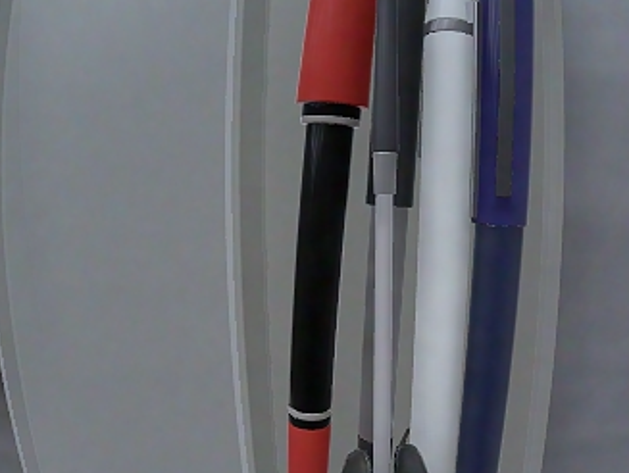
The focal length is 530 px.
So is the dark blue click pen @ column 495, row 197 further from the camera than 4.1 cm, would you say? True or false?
True.
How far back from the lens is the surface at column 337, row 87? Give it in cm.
Around 10.5 cm.
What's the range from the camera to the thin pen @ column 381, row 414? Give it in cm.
Around 9.9 cm.
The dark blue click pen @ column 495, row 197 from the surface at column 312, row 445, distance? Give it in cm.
Around 6.9 cm.
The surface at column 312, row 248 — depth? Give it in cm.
Around 11.2 cm.
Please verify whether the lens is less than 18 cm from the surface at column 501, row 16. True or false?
True.
